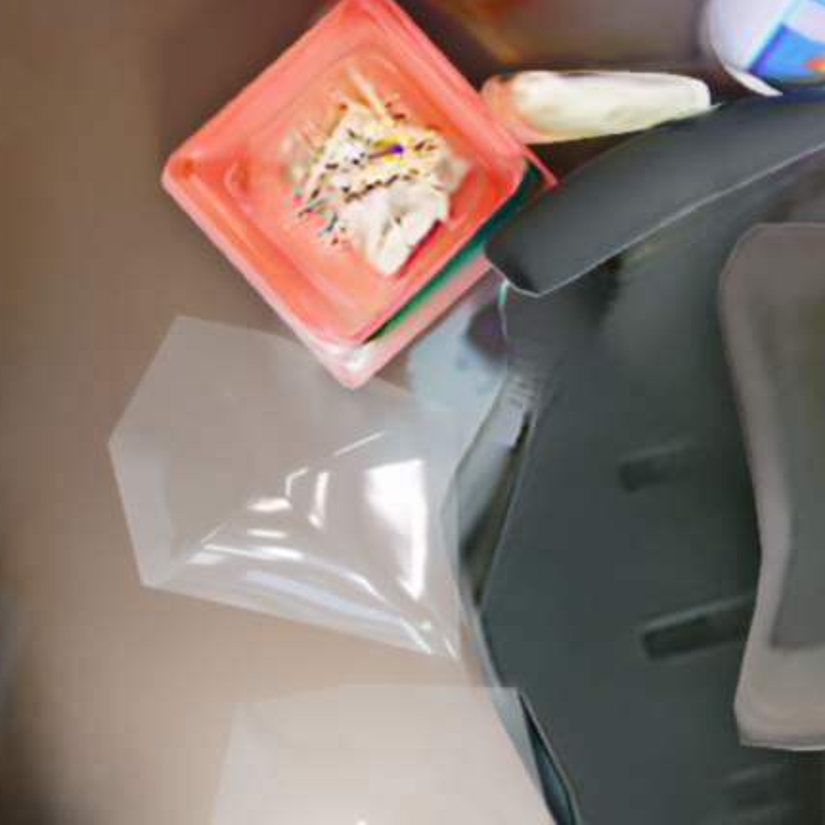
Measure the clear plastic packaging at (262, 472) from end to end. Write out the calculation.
Physical span ≈ 13.1 cm
Edges: (111, 436), (457, 519)
Span in the image = √((457 − 111)² + (519 − 436)²) = 356 px
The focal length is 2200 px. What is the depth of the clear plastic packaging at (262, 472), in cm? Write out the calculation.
Distance from the camera = focal length × physical span / span in the image = 2200 × 13.1 / 356 = 81.0 cm
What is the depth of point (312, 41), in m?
0.763
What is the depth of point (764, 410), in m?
0.764
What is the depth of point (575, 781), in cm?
79.6
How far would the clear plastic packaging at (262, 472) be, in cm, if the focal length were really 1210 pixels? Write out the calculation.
Distance from the camera = focal length × physical span / span in the image = 1210 × 13.1 / 356 = 44.5 cm
